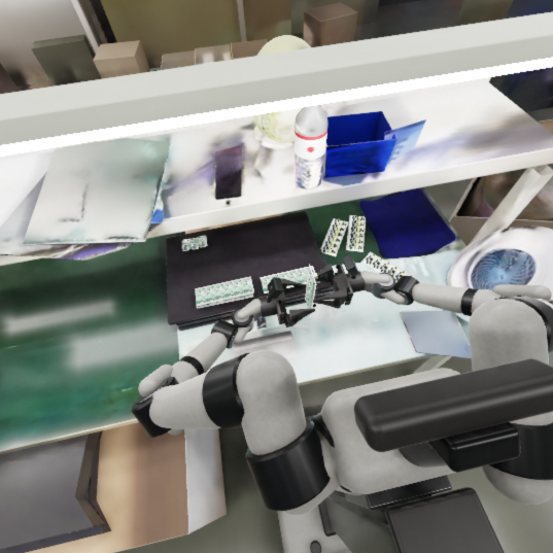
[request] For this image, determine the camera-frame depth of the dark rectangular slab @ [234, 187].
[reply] 75.8 cm.
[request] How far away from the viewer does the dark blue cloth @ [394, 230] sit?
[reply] 120.6 cm.
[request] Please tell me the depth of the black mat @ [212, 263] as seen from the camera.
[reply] 109.2 cm.
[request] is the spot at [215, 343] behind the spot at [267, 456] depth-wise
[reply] Yes.
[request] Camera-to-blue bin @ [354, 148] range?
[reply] 70.2 cm.
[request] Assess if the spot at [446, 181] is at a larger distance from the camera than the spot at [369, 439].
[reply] Yes.
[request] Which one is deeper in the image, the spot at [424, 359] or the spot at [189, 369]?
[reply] The spot at [424, 359].
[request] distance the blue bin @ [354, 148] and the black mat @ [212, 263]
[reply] 61.3 cm.
